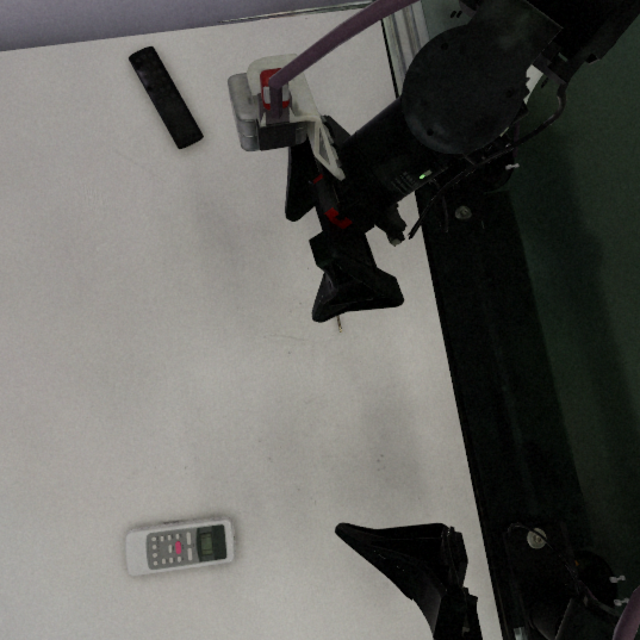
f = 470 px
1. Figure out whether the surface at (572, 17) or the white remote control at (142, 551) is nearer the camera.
The surface at (572, 17).
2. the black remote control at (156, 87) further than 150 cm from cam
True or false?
False.
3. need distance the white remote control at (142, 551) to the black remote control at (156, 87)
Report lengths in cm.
62.2 cm.
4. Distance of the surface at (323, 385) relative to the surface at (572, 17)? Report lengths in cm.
47.5 cm.
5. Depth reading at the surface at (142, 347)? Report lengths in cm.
62.3 cm.
